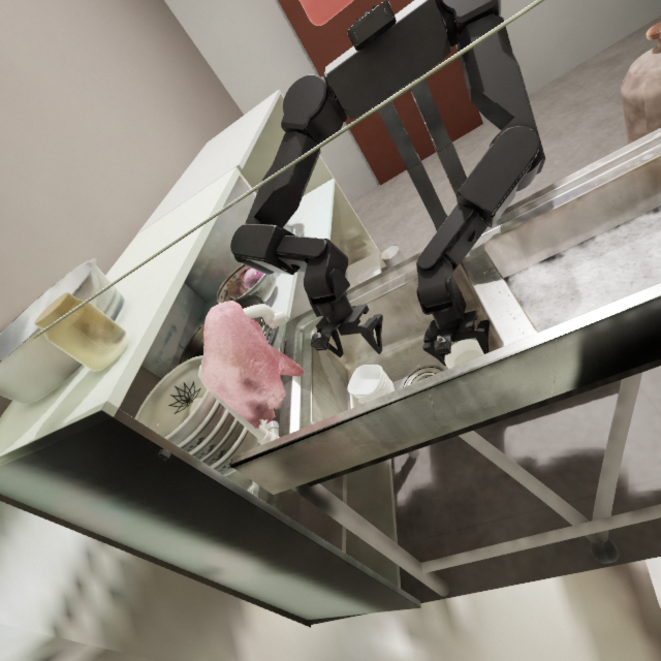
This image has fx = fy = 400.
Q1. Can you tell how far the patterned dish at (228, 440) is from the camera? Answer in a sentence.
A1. Relative to the camera, the patterned dish at (228, 440) sits at a depth of 74.3 centimetres.

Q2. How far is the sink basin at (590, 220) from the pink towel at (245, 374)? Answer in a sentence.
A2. The 3D distance between the sink basin at (590, 220) and the pink towel at (245, 374) comes to 78.5 centimetres.

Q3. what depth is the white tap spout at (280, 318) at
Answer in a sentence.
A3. By my estimate, the white tap spout at (280, 318) is 67.3 centimetres from the camera.

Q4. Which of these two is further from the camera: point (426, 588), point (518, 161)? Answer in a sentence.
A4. Ranking point (426, 588) and point (518, 161) by depth, the farther comes out as point (426, 588).

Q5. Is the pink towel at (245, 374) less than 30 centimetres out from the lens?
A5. No.

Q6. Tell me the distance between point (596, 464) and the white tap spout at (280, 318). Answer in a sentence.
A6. A straight line from point (596, 464) to the white tap spout at (280, 318) would be 105.7 centimetres long.

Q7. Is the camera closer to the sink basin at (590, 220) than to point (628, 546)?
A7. Yes.

